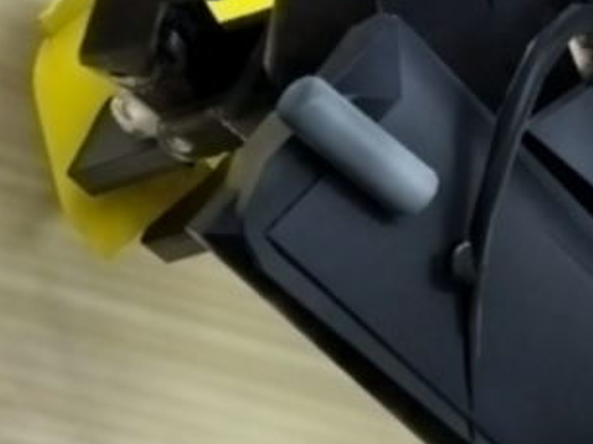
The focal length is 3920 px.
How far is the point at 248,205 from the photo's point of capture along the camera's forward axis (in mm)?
596

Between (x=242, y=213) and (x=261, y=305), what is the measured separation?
0.909 ft

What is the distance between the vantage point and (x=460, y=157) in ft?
1.998

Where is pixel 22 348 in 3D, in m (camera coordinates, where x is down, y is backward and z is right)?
(0.026, -0.803, -0.056)

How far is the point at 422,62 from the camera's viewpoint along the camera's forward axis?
0.611m

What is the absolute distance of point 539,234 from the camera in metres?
0.616

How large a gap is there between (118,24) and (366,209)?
13.8 cm

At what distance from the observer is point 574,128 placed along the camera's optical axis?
632 mm

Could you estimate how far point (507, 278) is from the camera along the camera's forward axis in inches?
24.19

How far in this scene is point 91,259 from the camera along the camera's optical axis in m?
0.840

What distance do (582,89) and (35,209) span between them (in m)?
0.227

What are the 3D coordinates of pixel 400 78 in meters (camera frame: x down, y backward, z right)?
(-0.022, -0.606, 0.016)

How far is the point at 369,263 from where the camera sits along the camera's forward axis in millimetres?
605

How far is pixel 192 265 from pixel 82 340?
2.11 inches

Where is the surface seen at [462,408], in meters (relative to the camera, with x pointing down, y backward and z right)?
(0.029, -0.615, 0.026)

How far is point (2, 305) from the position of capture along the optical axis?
80.8 cm
